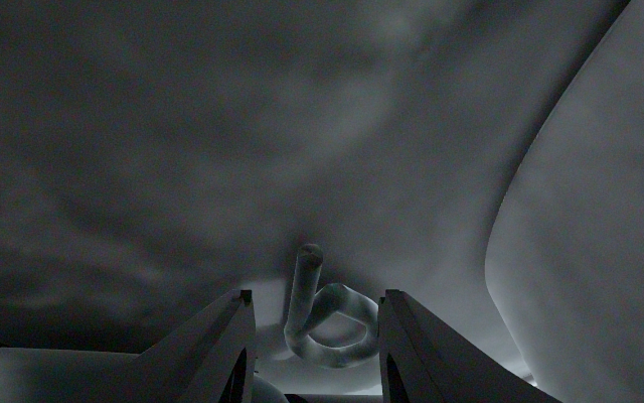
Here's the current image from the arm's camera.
the looped rod at pixel (x=325, y=300) observed depth (centimetres): 10
the surface at (x=462, y=256) observed depth (centimetres): 12
the surface at (x=273, y=150) observed depth (centimetres): 7
the surface at (x=329, y=365) observed depth (centimetres): 13
the surface at (x=255, y=167) observed depth (centimetres): 7
